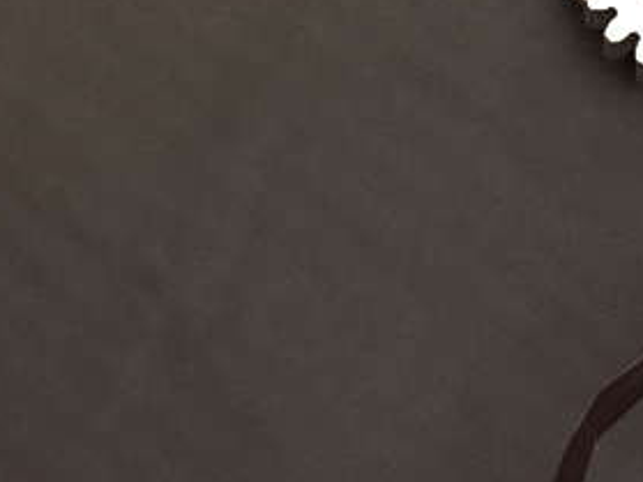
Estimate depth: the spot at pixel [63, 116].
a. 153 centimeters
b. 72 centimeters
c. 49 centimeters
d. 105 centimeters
d. 105 centimeters
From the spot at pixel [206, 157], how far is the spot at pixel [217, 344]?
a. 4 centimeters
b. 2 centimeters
a. 4 centimeters
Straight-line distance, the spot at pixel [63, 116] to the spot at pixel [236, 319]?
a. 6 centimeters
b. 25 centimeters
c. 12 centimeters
a. 6 centimeters
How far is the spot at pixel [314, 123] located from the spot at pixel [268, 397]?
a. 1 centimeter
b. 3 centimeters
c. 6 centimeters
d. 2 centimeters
c. 6 centimeters
